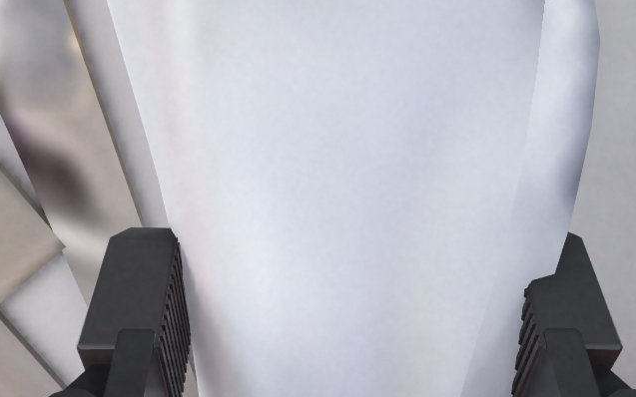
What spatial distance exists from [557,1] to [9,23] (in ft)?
0.313

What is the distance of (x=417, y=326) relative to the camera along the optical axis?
0.257ft

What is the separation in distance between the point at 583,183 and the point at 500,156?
0.254 ft

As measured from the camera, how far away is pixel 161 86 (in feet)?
0.243

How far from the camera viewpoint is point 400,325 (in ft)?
0.255

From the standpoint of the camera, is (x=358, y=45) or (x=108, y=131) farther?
(x=108, y=131)

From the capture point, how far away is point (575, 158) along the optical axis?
0.263 feet

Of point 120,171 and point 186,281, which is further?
point 120,171

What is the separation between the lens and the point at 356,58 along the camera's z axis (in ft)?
0.231

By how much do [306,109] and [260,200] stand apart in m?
0.010

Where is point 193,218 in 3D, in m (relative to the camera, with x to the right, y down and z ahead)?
(-0.014, 0.002, 0.079)

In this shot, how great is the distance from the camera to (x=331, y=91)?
0.230 feet

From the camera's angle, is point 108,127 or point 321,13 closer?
point 321,13

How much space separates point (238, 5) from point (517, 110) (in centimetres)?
3.1

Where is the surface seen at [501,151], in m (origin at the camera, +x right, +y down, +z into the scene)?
(0.019, -0.005, 0.076)

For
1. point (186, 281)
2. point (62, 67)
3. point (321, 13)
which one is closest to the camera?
point (321, 13)

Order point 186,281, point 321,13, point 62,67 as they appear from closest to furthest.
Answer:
point 321,13, point 186,281, point 62,67

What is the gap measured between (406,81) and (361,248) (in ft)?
0.057

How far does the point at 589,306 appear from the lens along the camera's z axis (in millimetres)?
79

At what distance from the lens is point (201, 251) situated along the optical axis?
3.14 inches

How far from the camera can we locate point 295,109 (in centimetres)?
7.0

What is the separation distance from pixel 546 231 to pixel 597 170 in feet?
0.235

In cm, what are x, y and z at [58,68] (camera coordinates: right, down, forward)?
(-4.7, -2.4, 13.2)
